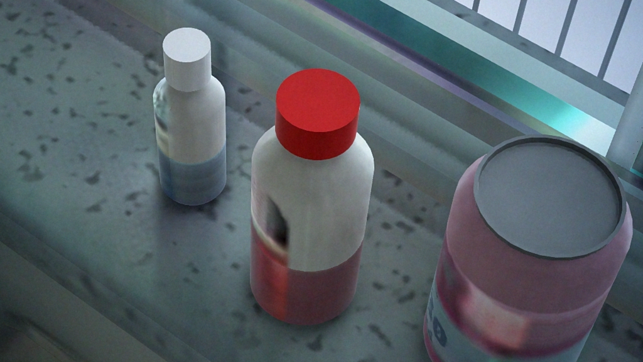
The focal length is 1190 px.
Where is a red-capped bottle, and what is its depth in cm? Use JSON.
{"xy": [316, 247], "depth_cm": 46.2}
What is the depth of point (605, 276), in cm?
41.9
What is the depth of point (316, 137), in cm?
42.1
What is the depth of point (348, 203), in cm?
44.6
